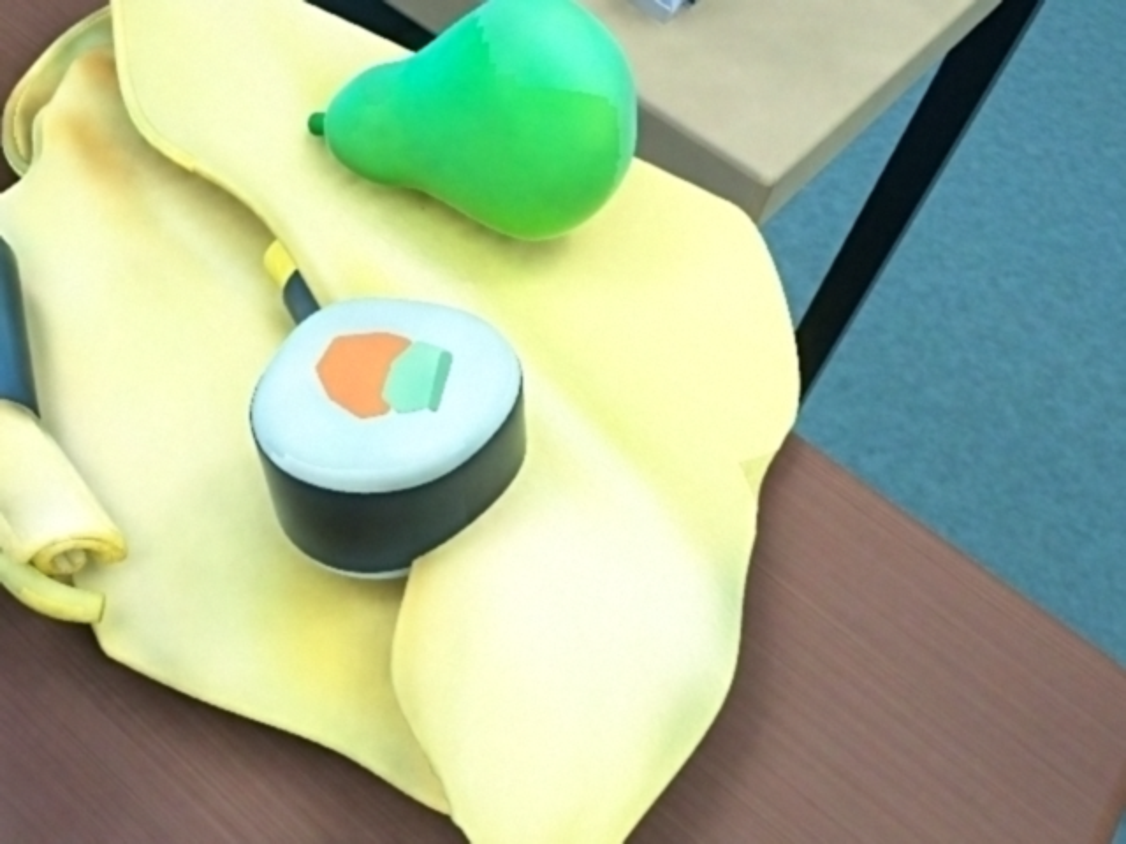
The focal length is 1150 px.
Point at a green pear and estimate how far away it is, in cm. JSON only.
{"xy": [548, 127], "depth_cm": 18.2}
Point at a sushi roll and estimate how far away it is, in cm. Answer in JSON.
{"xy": [359, 498], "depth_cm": 14.5}
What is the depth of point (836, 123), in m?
0.320
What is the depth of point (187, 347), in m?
0.188
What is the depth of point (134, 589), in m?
0.164
